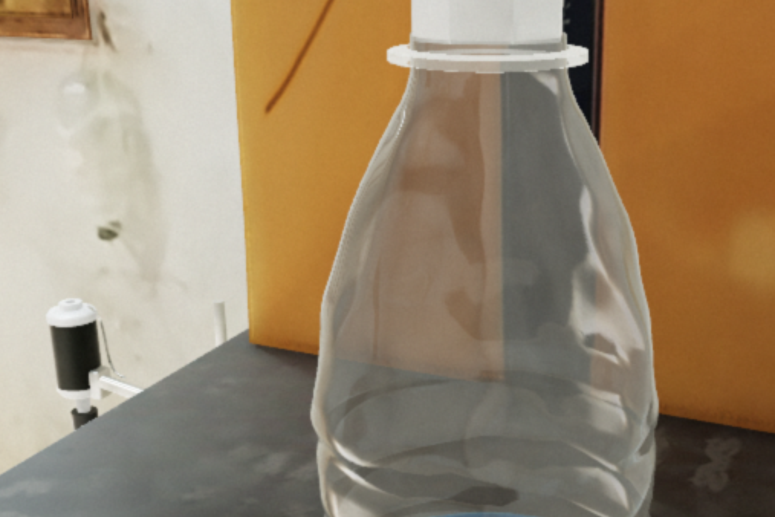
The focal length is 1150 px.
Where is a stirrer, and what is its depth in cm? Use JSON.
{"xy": [71, 347], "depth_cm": 127.3}
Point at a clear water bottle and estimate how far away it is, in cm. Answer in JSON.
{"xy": [441, 444], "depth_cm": 17.5}
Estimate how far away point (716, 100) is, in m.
0.500
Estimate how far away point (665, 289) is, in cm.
53.9
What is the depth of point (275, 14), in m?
0.583
